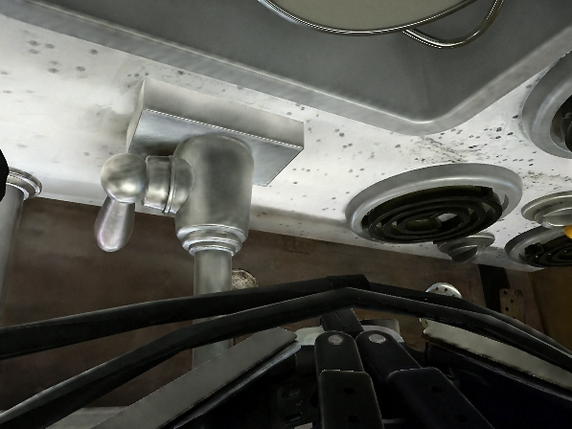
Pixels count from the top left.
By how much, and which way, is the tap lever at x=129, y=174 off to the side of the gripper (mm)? 86 mm to the left
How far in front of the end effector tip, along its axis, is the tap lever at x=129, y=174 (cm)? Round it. 6 cm
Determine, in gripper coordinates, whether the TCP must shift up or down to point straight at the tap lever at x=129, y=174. up
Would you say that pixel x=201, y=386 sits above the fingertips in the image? no
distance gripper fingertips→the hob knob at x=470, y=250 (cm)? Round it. 32 cm
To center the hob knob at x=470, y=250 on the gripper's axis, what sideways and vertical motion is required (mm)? 192 mm to the right and 63 mm down
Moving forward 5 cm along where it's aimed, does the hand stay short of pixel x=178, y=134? yes
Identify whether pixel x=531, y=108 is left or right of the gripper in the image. right
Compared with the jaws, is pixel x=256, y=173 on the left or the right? left
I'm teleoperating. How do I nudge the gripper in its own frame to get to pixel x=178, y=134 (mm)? 65 mm to the left, 61 mm up and 81 mm forward
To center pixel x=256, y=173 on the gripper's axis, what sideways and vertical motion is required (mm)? 23 mm to the left and 35 mm up
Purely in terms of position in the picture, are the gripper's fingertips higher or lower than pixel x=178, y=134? lower
